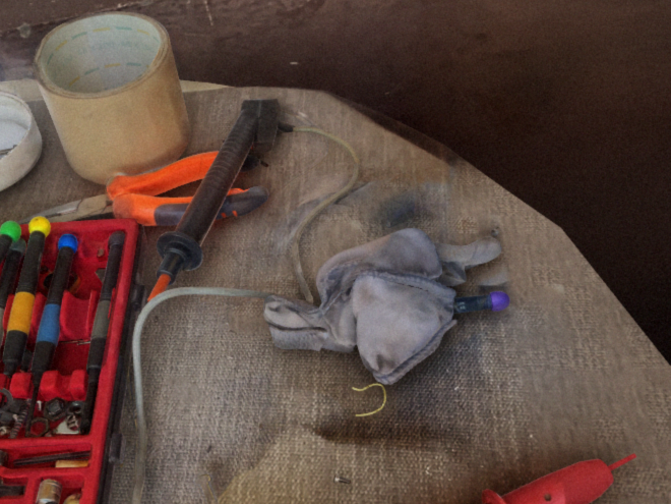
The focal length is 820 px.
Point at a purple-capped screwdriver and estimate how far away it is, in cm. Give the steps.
Position in the image: (464, 305)
Edge pixels: (453, 303), (510, 300)
Size in pixels = √((510 - 453)² + (303 - 300)²) = 57 px
Actual size ≈ 3.1 cm
Depth = focal length × actual size / size in pixels = 820 × 3.1 / 57 = 44.6 cm
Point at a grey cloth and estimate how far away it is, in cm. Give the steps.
Position in the image: (403, 303)
Edge pixels: (357, 246), (426, 356)
Size in pixels = √((426 - 357)² + (356 - 246)²) = 130 px
Actual size ≈ 6.9 cm
Depth = focal length × actual size / size in pixels = 820 × 6.9 / 130 = 43.5 cm
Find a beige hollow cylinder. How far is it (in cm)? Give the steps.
Position in the image: (95, 62)
Edge pixels: (50, 113), (177, 76)
Size in pixels = √((177 - 50)² + (113 - 76)²) = 132 px
Actual size ≈ 8.5 cm
Depth = focal length × actual size / size in pixels = 820 × 8.5 / 132 = 52.8 cm
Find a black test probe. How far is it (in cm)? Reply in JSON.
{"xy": [249, 122], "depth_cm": 53.9}
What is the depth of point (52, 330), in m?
0.456
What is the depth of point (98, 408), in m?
0.419
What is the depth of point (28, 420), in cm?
42.4
